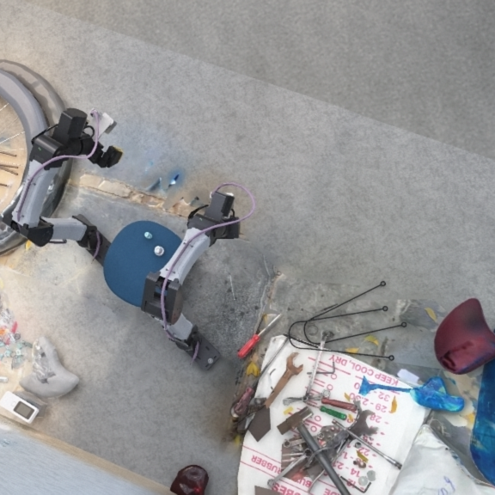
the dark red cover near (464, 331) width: 0.16 meters
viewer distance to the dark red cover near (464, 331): 2.08 meters
